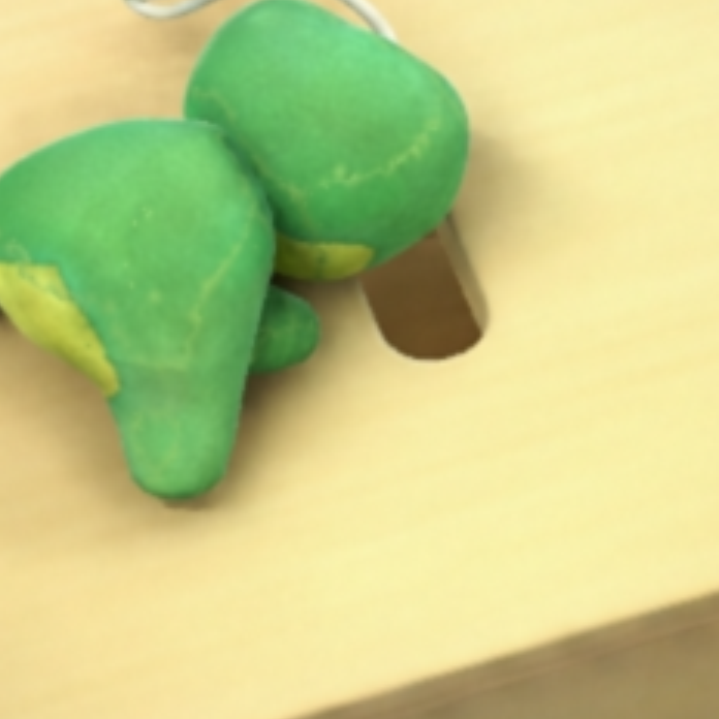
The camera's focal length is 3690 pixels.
In this picture, how far from the camera is the green plush toy at x=147, y=311? In m, please. Answer in JSON.
=> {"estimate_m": 0.461}
In this picture, how far from the camera is the surface at x=240, y=717? In m, please. Answer in JSON.
=> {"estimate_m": 0.458}
In this picture, how far from the camera is the surface at x=311, y=131? In m, please. Answer in JSON.
=> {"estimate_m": 0.472}
In this picture, how far from the camera is the surface at x=689, y=599? In m, please. Answer in JSON.
=> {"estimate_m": 0.468}
In this picture, how far from the camera is the surface at x=680, y=407? In m, please. Answer in JSON.
=> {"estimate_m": 0.483}
In this picture, how far from the camera is the surface at x=692, y=413? In m, please. Answer in JSON.
=> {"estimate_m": 0.482}
How far into the scene is the surface at x=264, y=144, counting from the camera? In m, please. Answer in JSON.
=> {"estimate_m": 0.471}
Could you estimate how far the surface at x=407, y=621 is from the camera? In m, please. Answer in JSON.
=> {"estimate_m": 0.465}
